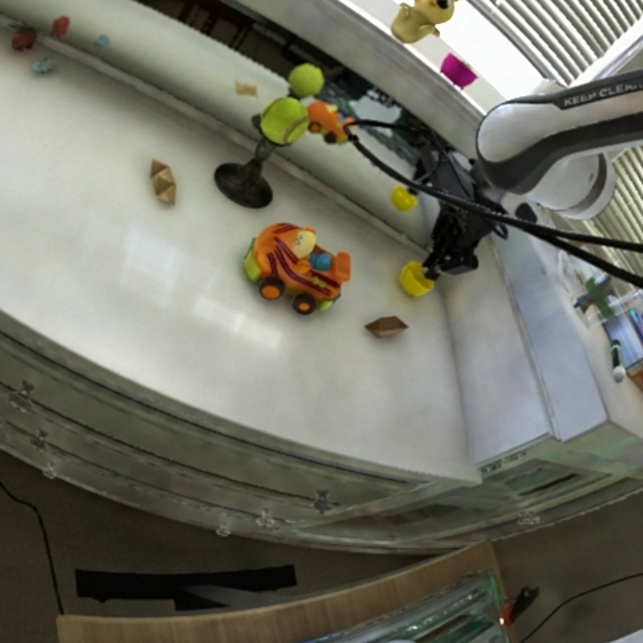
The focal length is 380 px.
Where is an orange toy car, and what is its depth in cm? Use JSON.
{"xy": [293, 265], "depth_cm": 40.6}
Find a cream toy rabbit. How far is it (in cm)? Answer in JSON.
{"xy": [439, 8], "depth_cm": 38.4}
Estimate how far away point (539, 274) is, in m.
0.486
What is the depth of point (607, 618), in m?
0.768
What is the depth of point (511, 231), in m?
0.568
